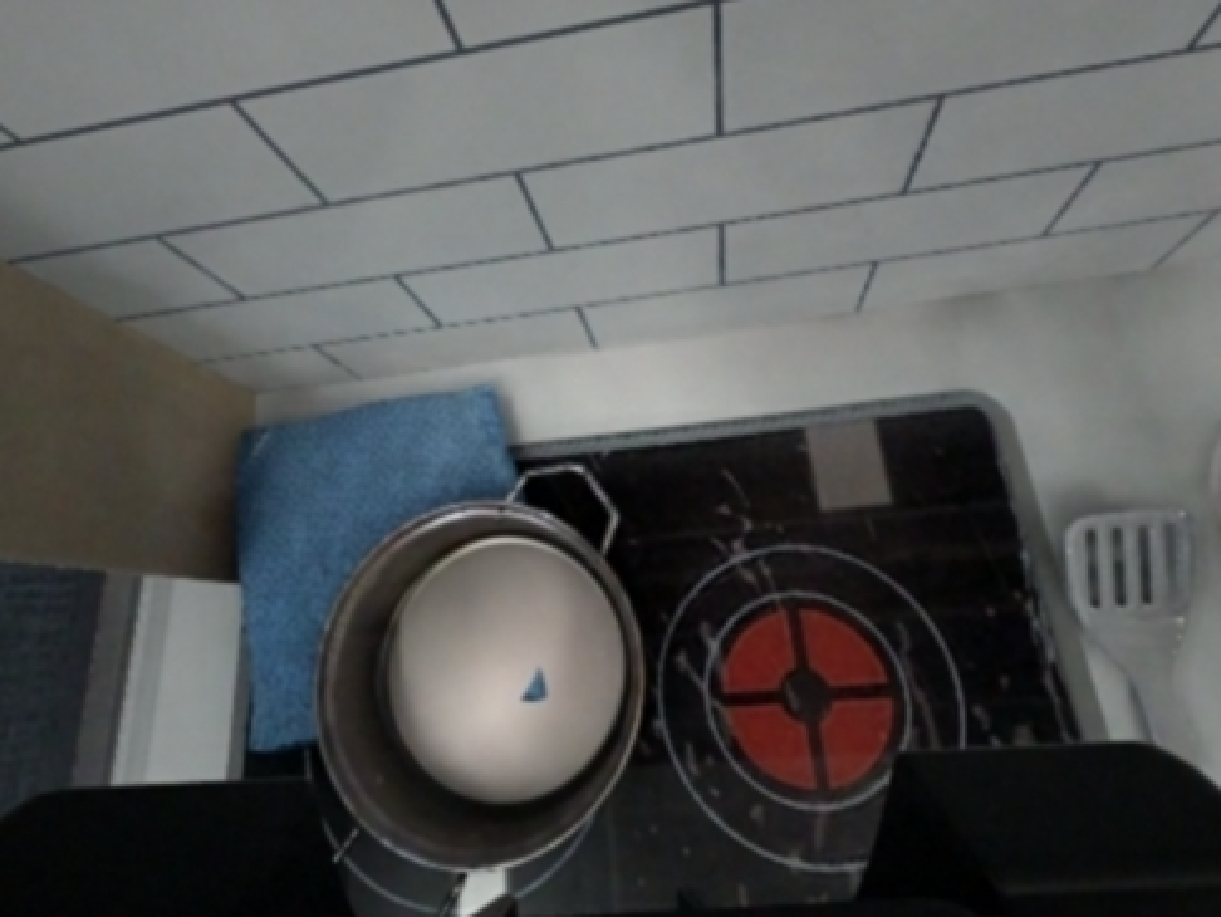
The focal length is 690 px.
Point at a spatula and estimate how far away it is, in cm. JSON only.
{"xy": [1159, 631], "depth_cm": 20.6}
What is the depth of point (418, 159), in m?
0.164
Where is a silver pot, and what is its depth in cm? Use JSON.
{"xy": [380, 712], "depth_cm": 22.9}
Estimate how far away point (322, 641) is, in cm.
21.1
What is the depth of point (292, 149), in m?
0.157
